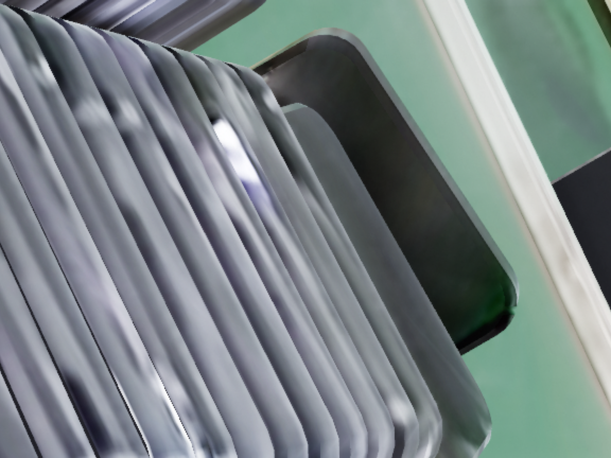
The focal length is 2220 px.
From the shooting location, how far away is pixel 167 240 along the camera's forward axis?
33.7 centimetres

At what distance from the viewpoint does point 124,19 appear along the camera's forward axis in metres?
0.432

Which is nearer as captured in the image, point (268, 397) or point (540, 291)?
point (268, 397)

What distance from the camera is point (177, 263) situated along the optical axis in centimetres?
33.6

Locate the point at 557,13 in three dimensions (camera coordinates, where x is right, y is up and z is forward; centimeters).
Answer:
(14.7, 12.6, 129.2)

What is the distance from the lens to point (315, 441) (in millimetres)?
351

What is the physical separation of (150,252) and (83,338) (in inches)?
1.56

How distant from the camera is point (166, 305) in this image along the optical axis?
323 millimetres

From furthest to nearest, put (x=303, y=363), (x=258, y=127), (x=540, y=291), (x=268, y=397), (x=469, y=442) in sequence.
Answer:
(x=540, y=291)
(x=469, y=442)
(x=258, y=127)
(x=303, y=363)
(x=268, y=397)

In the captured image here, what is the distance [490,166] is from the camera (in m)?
0.929

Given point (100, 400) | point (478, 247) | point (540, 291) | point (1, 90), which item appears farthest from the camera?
point (540, 291)

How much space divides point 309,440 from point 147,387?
5.4 centimetres

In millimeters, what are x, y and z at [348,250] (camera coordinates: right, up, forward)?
(8, -4, 415)

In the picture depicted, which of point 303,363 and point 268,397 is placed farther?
point 303,363

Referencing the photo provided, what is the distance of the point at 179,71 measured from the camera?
1.258ft

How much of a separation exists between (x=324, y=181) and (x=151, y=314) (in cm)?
15.9

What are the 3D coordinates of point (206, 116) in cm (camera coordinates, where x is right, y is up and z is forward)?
(-1.7, 1.9, 38.4)

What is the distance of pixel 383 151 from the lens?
0.506 metres

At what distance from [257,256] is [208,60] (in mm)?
50

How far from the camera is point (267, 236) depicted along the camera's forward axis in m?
0.379

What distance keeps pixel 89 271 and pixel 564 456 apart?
0.507m

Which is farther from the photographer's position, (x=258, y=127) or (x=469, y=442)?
(x=469, y=442)

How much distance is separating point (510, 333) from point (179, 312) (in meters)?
0.497
